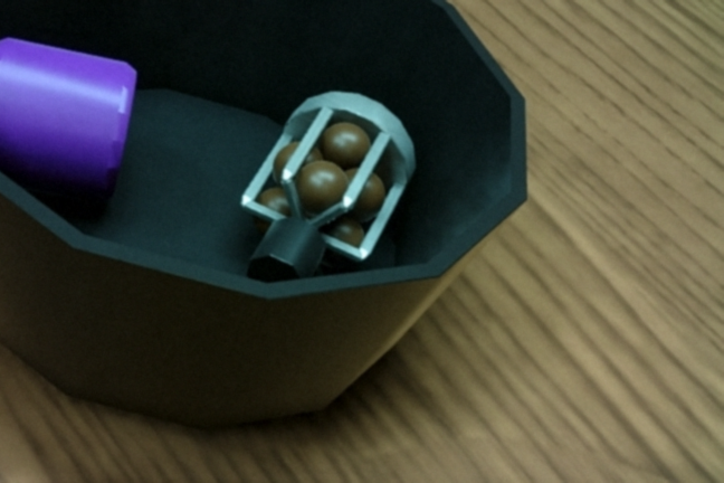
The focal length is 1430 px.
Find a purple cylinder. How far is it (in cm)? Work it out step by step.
Position in the image: (45, 105)
Opposite edges: (38, 192), (66, 50)
Span in the image = sqrt((66 - 38)**2 + (192 - 50)**2) = 145 px
Physical span ~ 3.0 cm
Depth = focal length * physical span / span in the image = 1430 * 3.0 / 145 = 29.6 cm
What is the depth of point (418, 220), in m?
0.32
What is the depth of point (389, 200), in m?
0.31
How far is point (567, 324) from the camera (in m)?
0.33
